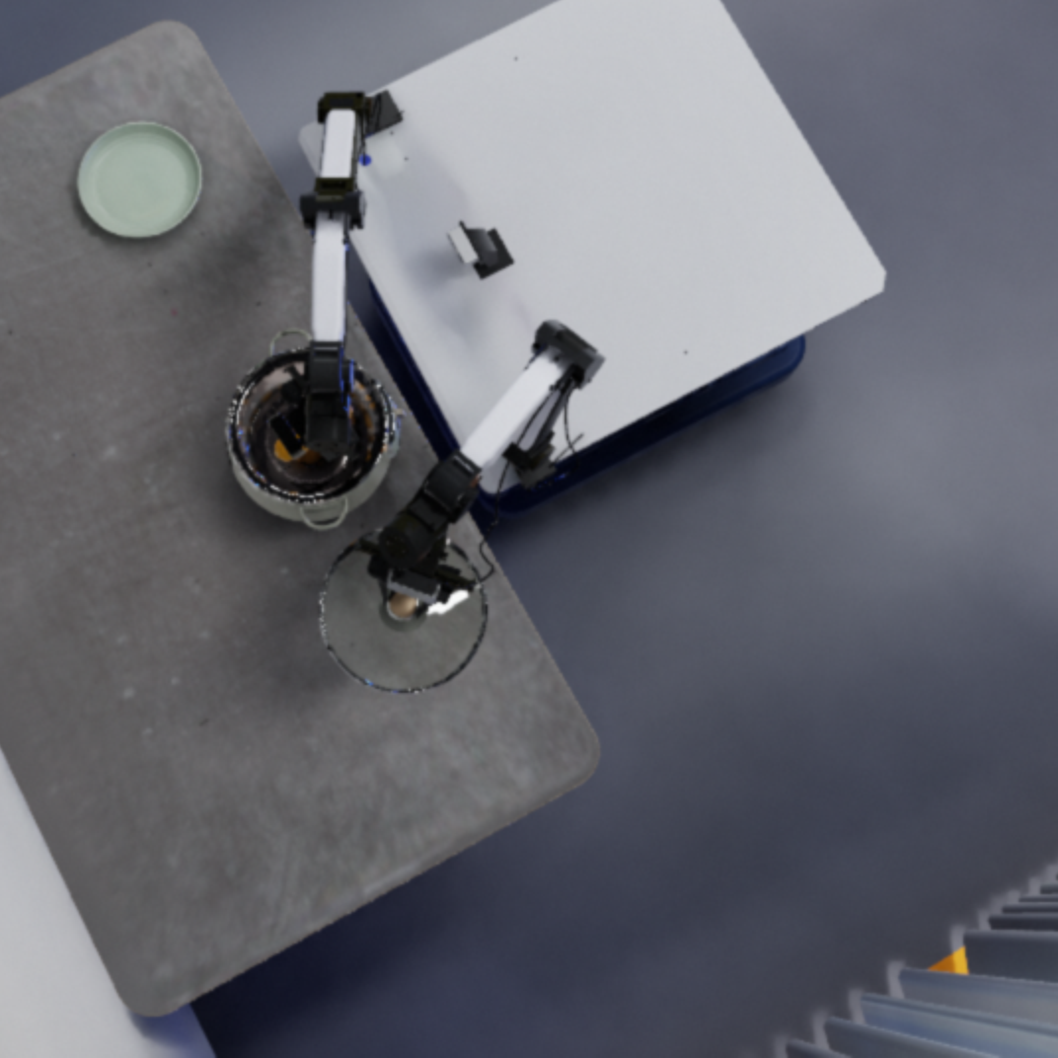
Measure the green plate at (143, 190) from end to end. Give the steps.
Real size ≈ 19.6 cm
Opposite edges: (76, 179), (201, 179)
Apparent size = 201 − 76 = 125 px
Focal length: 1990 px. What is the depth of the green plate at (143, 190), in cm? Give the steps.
Distance from the camera = focal length × real size ÷ apparent size = 1990 × 19.6 ÷ 125 = 312.0 cm
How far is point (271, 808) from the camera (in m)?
2.882
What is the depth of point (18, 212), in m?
3.152
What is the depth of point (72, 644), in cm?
295.1
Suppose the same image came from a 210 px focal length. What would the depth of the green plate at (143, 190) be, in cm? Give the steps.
Distance from the camera = focal length × real size ÷ apparent size = 210 × 19.6 ÷ 125 = 32.9 cm
